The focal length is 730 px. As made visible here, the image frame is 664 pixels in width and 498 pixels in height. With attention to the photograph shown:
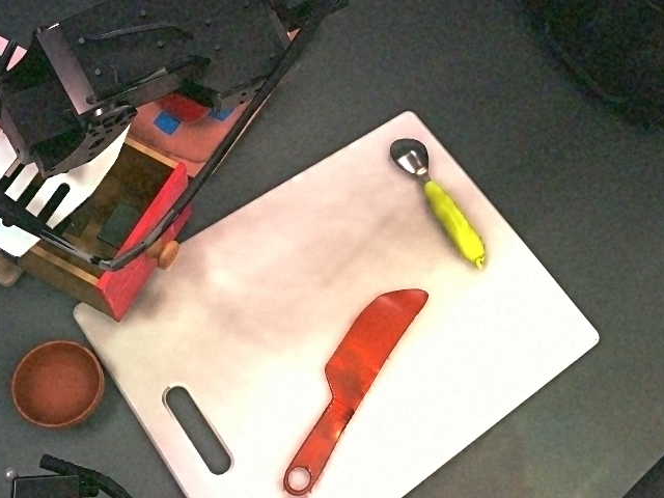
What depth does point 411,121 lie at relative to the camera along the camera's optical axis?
0.700 m

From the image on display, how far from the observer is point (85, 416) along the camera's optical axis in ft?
1.798

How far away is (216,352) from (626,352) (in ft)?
1.173

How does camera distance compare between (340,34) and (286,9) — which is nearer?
(286,9)

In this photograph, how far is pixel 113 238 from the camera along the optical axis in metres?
0.571

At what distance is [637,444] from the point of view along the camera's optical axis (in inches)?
24.28

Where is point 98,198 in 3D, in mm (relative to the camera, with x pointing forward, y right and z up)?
(620, -200, 43)

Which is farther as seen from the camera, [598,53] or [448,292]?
[598,53]

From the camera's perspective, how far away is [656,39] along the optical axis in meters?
0.690

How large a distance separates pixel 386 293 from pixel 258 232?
0.123m

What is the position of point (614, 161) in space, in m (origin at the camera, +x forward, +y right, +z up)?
(0.717, 0.277, 0.086)

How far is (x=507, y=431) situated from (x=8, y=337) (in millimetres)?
416

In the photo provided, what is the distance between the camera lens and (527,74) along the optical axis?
742 mm

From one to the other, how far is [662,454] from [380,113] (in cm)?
39.1

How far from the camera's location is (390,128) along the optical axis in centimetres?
69.4

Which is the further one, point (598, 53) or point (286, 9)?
point (598, 53)

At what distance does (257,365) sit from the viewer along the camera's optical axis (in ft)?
1.951
